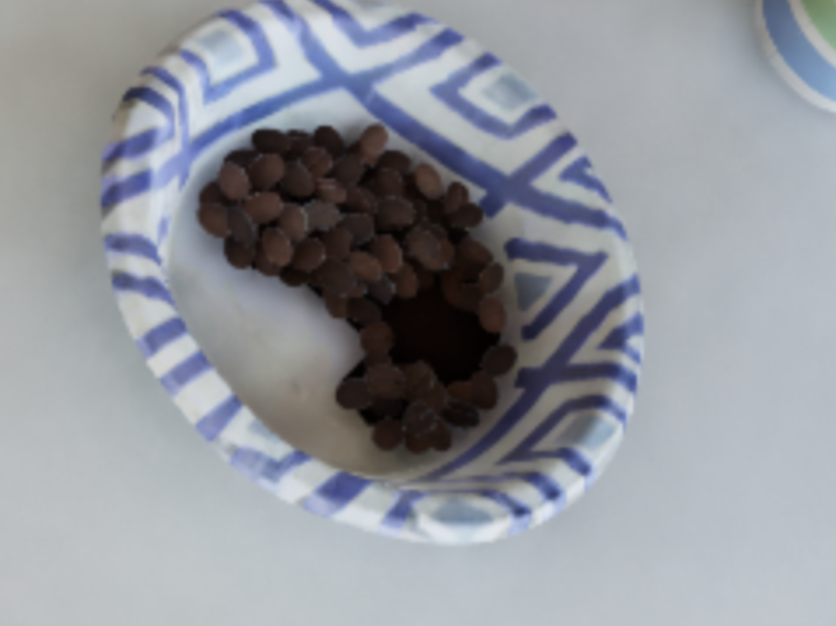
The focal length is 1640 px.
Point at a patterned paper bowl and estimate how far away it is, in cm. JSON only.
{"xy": [557, 285], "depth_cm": 45.1}
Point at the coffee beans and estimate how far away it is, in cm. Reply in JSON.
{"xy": [337, 159], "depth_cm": 45.6}
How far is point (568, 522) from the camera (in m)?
0.442
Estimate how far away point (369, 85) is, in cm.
45.5
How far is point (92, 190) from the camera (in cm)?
42.2
